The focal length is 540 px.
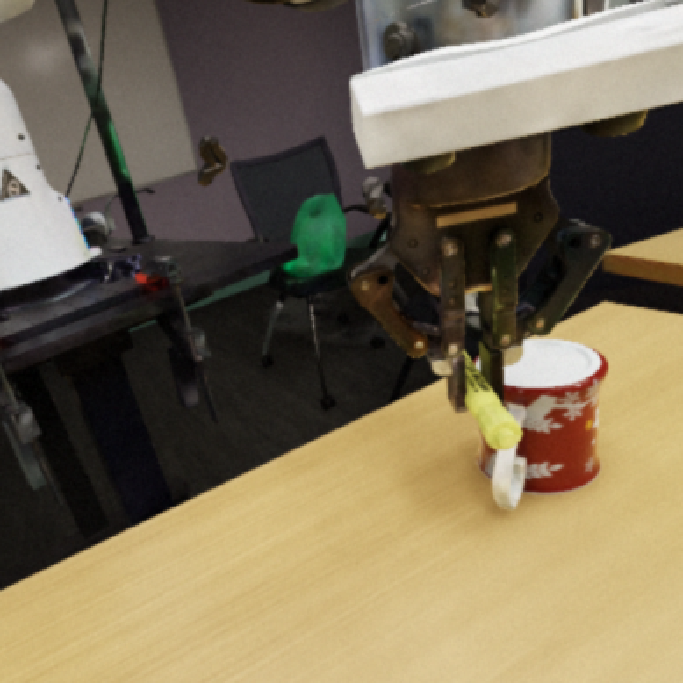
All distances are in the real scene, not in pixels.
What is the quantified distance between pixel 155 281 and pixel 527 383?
435 millimetres

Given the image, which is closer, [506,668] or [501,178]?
[501,178]

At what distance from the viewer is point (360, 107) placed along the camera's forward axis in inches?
7.38

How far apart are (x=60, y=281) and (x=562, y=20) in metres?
0.735

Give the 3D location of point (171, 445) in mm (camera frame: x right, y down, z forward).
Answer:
(-700, 428, 2040)

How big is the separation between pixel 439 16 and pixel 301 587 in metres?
0.338

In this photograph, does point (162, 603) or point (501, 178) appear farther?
point (162, 603)

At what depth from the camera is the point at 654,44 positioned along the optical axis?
0.615 feet

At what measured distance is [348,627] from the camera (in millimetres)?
336

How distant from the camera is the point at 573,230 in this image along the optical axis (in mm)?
299

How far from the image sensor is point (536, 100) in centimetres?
19.0

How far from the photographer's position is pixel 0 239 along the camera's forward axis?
0.603 metres

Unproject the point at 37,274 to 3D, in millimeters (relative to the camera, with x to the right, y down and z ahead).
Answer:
(-378, -77, 620)

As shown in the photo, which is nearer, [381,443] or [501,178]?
[501,178]

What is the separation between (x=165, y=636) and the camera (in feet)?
1.114

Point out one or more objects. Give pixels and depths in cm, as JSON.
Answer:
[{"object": "green bag", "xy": [320, 250], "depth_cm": 220.4}]

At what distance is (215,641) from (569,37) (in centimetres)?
36.2

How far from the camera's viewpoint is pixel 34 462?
560mm
